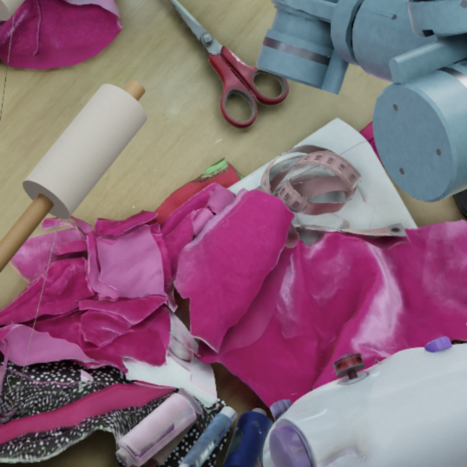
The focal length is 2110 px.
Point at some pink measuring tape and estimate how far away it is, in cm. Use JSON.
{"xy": [303, 192], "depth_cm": 160.1}
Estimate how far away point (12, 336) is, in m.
1.502
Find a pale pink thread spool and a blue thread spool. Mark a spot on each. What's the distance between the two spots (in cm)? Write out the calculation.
Pale pink thread spool: at (183, 412), depth ≈ 146.4 cm
Blue thread spool: at (203, 444), depth ≈ 147.9 cm
Offset across the image ≈ 2.8 cm
Depth offset = 147.9 − 146.4 = 1.5 cm
Distance = √(offset across the image² + depth offset²) = √(2.8² + 1.5²) = 3.2 cm
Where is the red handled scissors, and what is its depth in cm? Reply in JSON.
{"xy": [221, 58], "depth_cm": 163.0}
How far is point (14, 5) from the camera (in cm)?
89.2
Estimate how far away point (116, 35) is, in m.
1.623
